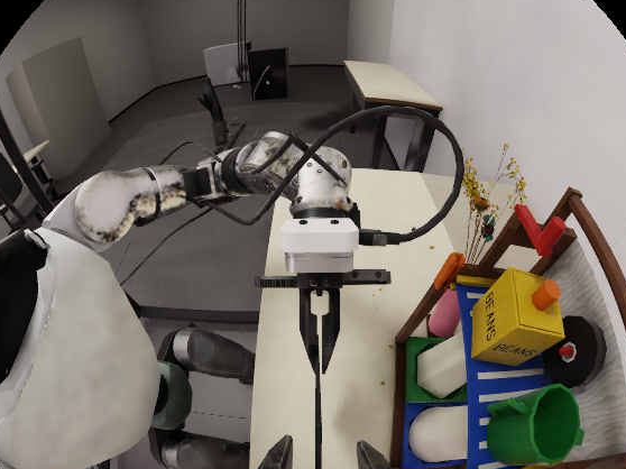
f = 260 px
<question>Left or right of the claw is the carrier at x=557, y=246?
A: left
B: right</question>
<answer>B: right</answer>
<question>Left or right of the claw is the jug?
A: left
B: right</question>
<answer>B: right</answer>
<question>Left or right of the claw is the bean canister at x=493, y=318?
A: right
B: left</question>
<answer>A: right</answer>
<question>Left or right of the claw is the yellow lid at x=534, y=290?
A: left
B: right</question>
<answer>B: right</answer>
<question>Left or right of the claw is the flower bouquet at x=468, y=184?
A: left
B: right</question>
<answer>B: right</answer>
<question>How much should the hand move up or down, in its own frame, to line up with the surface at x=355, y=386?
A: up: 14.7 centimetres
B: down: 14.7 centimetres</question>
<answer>B: down: 14.7 centimetres</answer>
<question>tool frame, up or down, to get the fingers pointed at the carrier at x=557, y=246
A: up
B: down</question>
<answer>A: up</answer>
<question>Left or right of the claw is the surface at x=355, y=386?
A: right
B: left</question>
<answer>A: right</answer>
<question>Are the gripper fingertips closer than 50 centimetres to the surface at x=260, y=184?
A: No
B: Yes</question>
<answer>B: Yes</answer>
